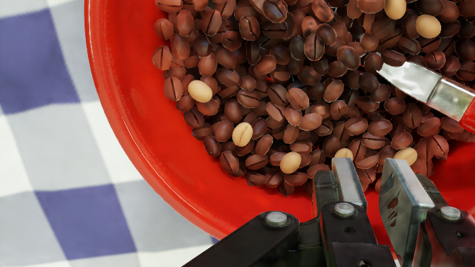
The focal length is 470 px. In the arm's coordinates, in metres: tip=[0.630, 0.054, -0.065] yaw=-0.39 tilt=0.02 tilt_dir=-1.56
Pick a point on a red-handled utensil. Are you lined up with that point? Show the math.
Red-handled utensil: at (444, 91)
Going straight down, the gripper lands at: (355, 153)
Offset right in the picture ≈ 0.026 m
Offset up in the picture ≈ 0.031 m
Picture right, in the arm's axes = (cos(yaw), sin(yaw)) = (cos(-0.39), sin(-0.39)) = (0.925, -0.380)
Picture up, in the arm's axes = (-sin(yaw), cos(yaw)) = (0.380, 0.925)
Move = offset right * picture right + offset up * picture up = 0.026 * (0.925, -0.380) + 0.031 * (0.380, 0.925) = (0.036, 0.019) m
New position = tip + move = (0.630, 0.054) + (0.036, 0.019) = (0.666, 0.073) m
Length of the move = sqrt(0.036^2 + 0.019^2) = 0.041 m
Lined up (within 0.02 m)? 0.041 >= 0.02, so no
